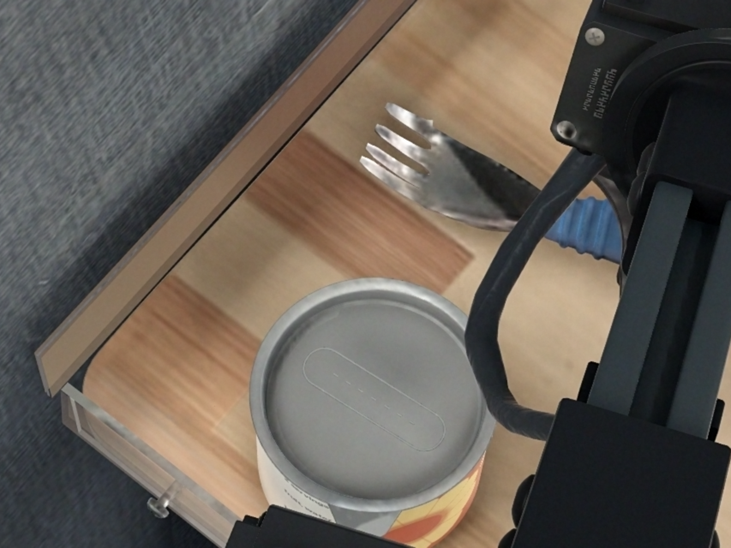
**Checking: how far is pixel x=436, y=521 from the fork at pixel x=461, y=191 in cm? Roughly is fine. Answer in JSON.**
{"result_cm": 10}

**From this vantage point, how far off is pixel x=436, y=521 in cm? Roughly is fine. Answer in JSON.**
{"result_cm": 70}

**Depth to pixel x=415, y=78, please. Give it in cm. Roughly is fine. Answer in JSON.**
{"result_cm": 78}

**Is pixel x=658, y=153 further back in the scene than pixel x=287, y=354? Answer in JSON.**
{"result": false}

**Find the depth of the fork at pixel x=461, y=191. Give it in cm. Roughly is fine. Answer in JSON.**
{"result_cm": 73}

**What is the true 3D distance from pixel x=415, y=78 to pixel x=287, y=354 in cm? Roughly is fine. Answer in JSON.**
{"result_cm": 12}

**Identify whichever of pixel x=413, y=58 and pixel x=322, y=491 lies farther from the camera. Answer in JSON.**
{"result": "pixel x=413, y=58"}

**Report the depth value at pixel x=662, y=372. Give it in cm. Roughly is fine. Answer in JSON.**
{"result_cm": 43}

